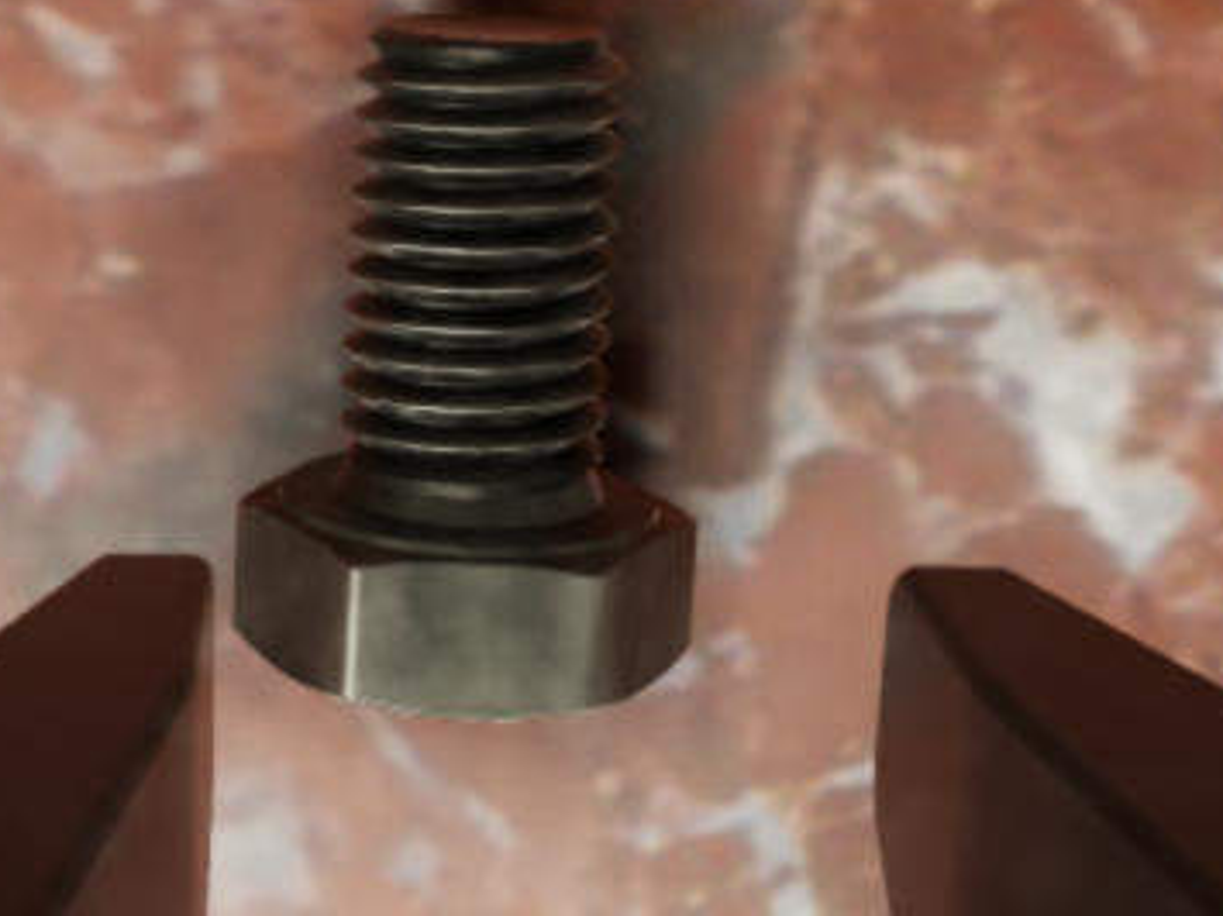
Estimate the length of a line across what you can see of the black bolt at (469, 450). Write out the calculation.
True size ≈ 3.5 cm
Edges: (459, 719), (486, 14)
Size in the image = √((486 − 459)² + (719 − 14)²) = 706 px
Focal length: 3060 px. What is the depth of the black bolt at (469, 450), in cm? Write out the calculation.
Distance = focal length × true size / size in the image = 3060 × 3.5 / 706 = 15.2 cm
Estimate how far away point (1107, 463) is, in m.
0.17
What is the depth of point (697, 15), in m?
0.16
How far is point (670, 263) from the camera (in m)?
0.17
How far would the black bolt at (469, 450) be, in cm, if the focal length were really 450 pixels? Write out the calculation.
Distance = focal length × true size / size in the image = 450 × 3.5 / 706 = 2.2 cm
